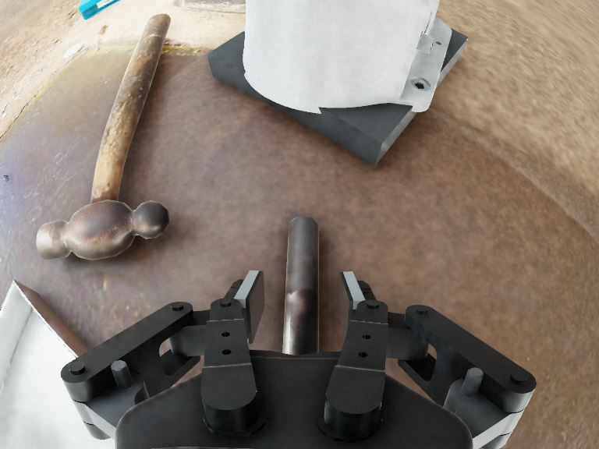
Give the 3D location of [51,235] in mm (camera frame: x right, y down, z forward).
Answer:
(-171, 8, 161)

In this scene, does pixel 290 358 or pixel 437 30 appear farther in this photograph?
pixel 437 30

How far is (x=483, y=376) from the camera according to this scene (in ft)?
0.216

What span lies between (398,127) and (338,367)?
178 millimetres

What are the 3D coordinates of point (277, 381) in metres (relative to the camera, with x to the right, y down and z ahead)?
(-0.006, 0.041, 0.071)

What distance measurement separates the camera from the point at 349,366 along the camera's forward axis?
2.67 inches

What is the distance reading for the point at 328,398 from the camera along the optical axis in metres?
0.054

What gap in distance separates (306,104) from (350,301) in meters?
0.138

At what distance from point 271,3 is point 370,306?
0.171m

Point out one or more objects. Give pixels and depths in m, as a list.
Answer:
- dark metal rod (303, 293): 0.155 m
- hammer (86, 228): 0.158 m

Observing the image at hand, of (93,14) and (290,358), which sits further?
(93,14)

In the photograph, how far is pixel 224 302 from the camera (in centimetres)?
11.0

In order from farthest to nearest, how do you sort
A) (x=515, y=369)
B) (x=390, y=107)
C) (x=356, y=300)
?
(x=390, y=107) → (x=356, y=300) → (x=515, y=369)

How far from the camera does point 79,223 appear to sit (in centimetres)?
15.8

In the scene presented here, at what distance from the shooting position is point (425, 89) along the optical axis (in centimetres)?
20.2

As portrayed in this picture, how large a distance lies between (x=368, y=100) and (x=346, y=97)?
1.6cm

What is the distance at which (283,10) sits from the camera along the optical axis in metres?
0.145

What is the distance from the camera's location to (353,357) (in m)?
0.072
